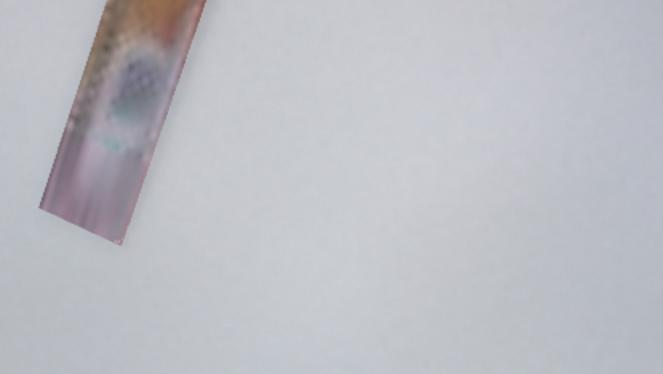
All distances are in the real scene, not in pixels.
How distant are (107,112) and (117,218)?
36mm

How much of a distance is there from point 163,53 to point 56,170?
0.189 feet

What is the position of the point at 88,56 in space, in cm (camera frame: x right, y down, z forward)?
(-8.3, -4.5, 38.5)

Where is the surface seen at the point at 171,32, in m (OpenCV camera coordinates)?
(-0.053, -0.051, 0.373)

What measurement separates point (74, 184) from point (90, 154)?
0.042 ft

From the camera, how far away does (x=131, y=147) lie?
0.38 metres

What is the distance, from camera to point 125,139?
0.38 m

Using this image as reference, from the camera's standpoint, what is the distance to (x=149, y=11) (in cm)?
37.4

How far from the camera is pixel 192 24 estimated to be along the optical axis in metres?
0.37

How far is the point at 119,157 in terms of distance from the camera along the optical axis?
0.38 metres

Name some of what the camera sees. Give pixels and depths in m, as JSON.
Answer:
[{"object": "thin rectangular packet", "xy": [136, 42], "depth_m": 0.376}]

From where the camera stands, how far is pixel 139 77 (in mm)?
377

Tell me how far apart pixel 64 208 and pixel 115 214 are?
0.066ft

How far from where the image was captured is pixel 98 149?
383 millimetres

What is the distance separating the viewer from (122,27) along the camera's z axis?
1.240 feet
